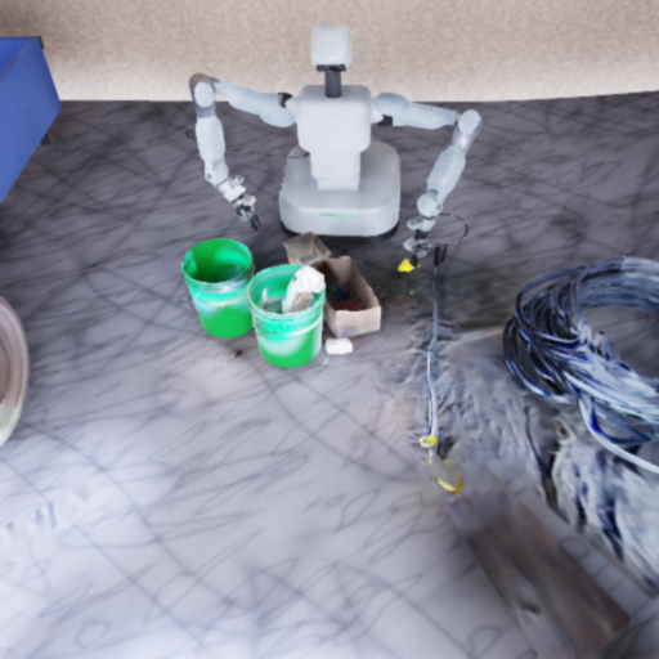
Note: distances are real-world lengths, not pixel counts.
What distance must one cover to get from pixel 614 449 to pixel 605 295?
76.9 cm

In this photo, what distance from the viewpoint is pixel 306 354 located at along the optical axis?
9.171 ft

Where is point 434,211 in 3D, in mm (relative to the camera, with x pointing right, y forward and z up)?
(415, 2705, 466)

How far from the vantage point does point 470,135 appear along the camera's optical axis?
2.69 m

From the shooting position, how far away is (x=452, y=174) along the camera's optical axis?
269.7 cm

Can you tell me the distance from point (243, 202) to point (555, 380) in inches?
58.03

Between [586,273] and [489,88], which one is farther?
[489,88]

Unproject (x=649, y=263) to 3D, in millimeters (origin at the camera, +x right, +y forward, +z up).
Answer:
(1323, 2830, 274)

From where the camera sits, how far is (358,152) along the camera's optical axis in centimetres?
288.9

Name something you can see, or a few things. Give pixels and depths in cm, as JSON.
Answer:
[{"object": "cable coil", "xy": [547, 312], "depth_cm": 280.2}, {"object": "brown cardboard box", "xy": [345, 276], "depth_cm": 313.4}, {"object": "thin pole", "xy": [427, 443], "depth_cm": 252.2}, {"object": "large green bucket", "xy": [213, 276], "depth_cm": 301.8}]

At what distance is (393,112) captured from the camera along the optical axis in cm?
274.3

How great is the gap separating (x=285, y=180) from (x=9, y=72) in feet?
4.13

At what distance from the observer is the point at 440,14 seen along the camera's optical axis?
388.0 cm

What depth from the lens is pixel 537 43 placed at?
156.00 inches

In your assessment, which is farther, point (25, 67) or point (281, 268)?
point (25, 67)

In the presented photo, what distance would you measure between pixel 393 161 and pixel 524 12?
1.31 meters

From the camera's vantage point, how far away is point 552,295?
2.75 meters

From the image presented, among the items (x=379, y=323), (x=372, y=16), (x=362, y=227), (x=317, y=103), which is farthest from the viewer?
(x=372, y=16)
